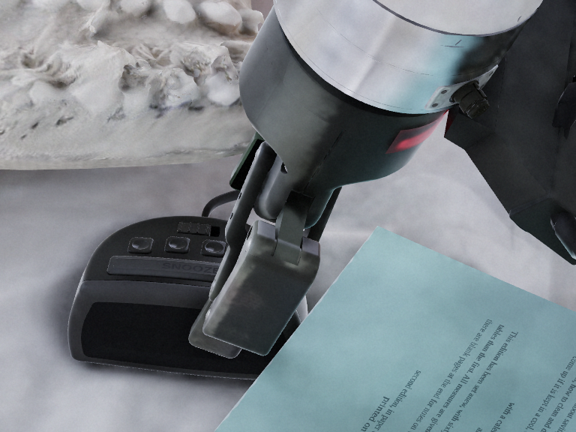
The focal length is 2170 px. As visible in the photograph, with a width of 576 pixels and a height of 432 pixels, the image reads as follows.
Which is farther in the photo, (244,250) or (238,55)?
(238,55)

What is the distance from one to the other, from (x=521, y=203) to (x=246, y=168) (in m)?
0.19

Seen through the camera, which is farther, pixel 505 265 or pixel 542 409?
pixel 505 265

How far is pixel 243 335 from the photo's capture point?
0.83 meters

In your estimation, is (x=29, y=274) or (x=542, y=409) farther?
(x=29, y=274)

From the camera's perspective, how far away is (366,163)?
799 millimetres

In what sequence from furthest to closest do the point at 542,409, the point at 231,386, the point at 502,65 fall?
the point at 231,386
the point at 542,409
the point at 502,65

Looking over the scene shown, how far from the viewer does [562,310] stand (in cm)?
89.9

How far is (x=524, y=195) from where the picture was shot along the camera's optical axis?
769 mm

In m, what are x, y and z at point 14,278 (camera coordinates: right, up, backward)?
(-0.119, -0.027, -0.943)

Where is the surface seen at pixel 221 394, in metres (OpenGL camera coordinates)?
(-0.028, -0.075, -0.916)

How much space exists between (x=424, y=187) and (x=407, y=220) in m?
0.02

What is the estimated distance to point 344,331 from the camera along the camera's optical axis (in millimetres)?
891

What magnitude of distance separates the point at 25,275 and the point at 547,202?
0.28 metres

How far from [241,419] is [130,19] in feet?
0.61

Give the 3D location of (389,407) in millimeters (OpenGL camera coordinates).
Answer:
(40, -76, -865)

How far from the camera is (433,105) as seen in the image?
76.2 cm

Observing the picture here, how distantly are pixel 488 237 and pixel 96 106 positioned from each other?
0.18 metres

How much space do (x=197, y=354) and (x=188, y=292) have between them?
0.097 ft

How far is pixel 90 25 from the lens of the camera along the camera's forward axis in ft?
2.99

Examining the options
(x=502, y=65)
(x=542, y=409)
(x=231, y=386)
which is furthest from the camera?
(x=231, y=386)

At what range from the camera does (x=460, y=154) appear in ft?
3.24

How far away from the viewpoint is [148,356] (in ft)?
3.00
